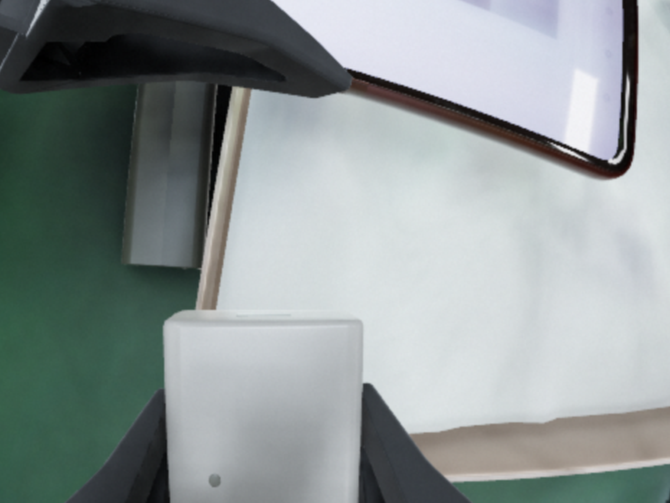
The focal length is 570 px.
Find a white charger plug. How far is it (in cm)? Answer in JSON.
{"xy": [234, 382], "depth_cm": 12.0}
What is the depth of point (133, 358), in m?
0.386
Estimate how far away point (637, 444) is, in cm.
20.0
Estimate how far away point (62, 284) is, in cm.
38.5
